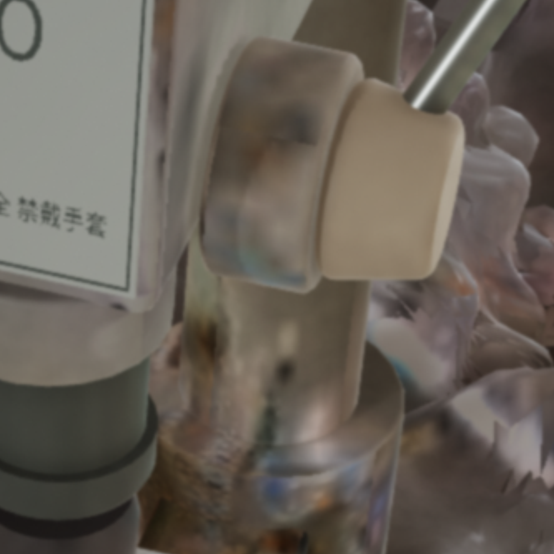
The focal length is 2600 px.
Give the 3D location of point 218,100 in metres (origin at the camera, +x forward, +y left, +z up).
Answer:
(0.624, 0.014, 0.042)

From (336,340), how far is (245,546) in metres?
0.08

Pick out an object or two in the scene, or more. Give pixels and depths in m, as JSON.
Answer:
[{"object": "drill press handle", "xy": [408, 218], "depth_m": 0.612}]

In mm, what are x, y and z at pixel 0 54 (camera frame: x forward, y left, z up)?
(570, 60, 49)

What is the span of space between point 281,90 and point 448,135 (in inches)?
1.62

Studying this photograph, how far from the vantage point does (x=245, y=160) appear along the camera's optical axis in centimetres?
60.8

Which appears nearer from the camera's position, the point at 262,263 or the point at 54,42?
the point at 54,42

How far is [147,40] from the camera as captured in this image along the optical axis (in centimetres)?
55.8

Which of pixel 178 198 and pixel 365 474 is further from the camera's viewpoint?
pixel 365 474

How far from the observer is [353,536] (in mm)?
975

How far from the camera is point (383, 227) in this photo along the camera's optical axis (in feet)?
2.01

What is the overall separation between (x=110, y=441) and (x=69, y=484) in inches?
0.57

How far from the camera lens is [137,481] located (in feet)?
2.14

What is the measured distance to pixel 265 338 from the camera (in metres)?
0.93

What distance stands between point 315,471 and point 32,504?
31.1 centimetres

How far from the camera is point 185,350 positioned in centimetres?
95.8

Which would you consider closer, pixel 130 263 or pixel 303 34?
pixel 130 263

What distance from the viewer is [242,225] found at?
2.012 feet
